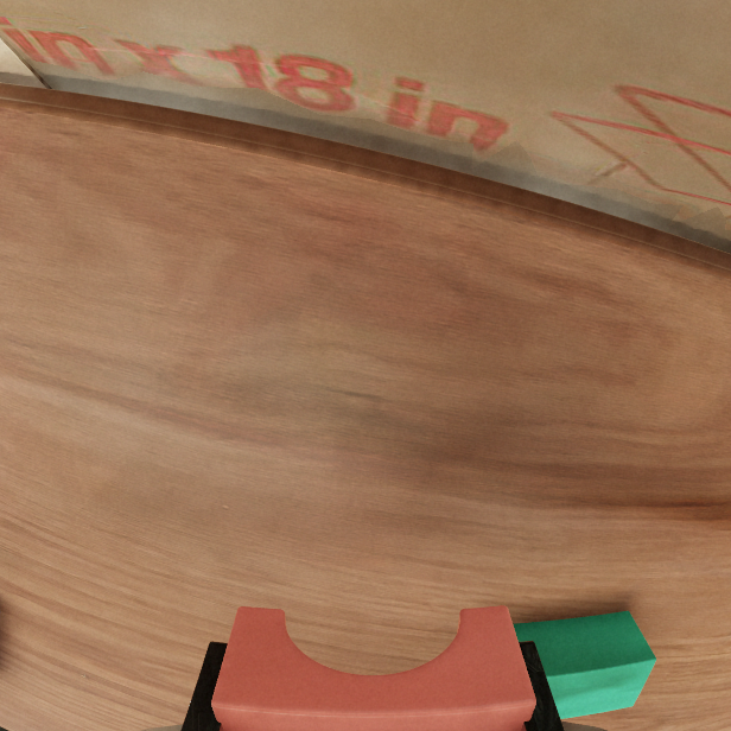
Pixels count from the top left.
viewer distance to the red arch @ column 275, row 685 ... 93 mm
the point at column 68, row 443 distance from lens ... 166 mm
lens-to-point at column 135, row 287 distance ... 149 mm
